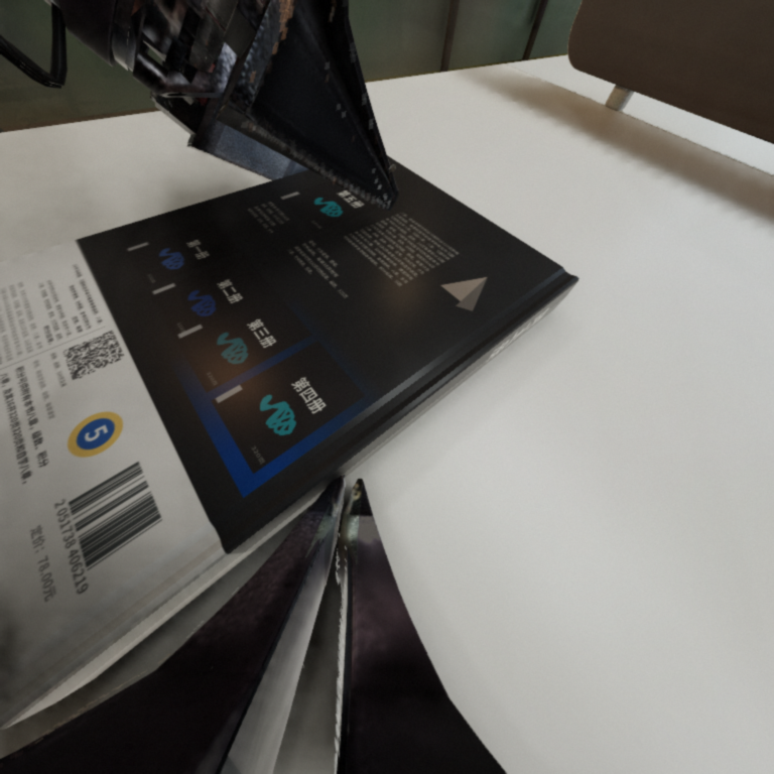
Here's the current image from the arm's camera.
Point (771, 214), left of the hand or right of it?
right

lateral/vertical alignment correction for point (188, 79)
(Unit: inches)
left by 2.7 in, then up by 5.7 in

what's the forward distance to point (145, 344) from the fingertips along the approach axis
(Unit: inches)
1.0 in

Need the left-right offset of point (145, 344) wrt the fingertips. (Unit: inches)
left by 3.3 in

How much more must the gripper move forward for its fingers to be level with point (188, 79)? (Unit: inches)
3.1 in

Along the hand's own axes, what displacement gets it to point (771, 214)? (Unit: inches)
right by 14.1 in, then up by 4.5 in, then forward by 8.7 in

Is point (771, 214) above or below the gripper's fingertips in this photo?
above

